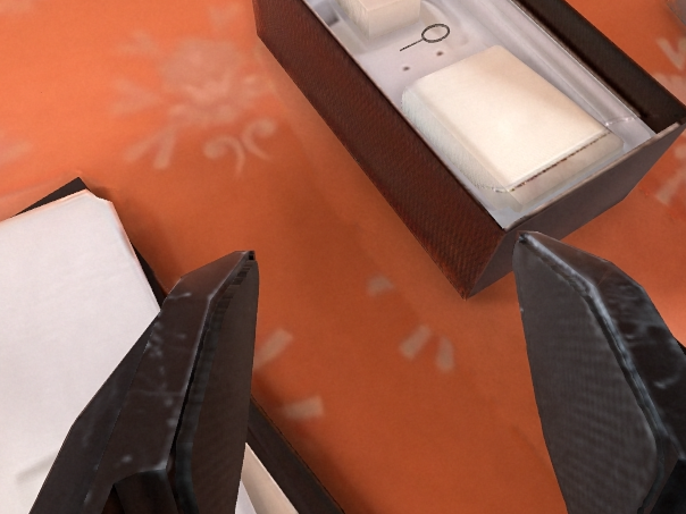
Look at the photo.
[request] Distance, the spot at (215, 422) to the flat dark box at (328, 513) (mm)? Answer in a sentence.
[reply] That's roughly 150 millimeters.
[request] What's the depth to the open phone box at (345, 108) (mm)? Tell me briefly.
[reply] 251 millimeters or so.
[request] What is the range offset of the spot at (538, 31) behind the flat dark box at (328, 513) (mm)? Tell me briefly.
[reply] Approximately 52 millimeters.
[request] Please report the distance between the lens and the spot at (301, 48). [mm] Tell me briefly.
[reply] Close to 261 millimeters.
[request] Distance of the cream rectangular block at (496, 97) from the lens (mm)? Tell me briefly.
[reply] Close to 236 millimeters.
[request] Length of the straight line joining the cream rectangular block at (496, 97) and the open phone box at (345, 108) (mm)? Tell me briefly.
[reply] Straight line: 64 millimeters.
